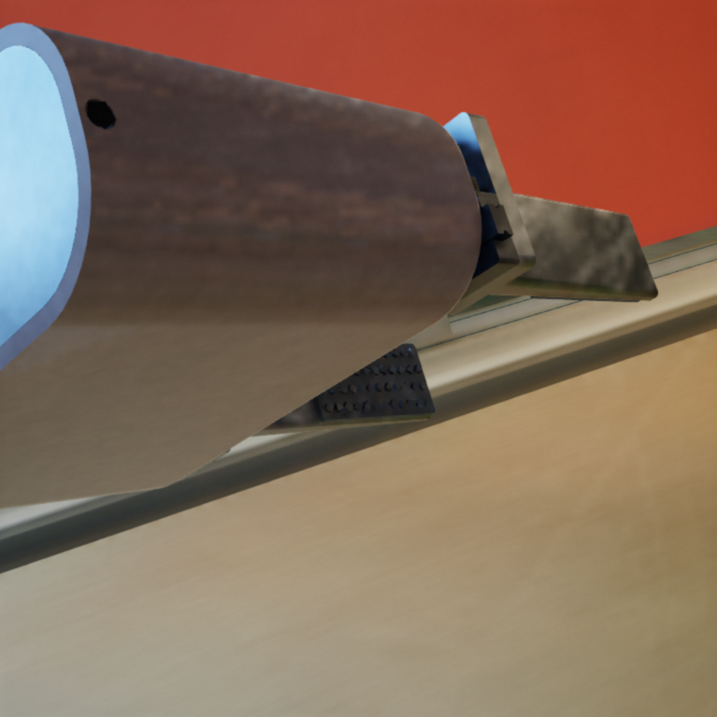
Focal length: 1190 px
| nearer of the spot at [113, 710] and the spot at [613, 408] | the spot at [113, 710] |
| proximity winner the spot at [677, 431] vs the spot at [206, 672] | the spot at [206, 672] |
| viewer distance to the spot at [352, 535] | 0.763 metres |
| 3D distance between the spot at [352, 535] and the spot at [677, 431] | 0.256 metres |
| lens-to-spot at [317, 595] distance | 0.689 metres |
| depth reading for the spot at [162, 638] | 0.668 metres |
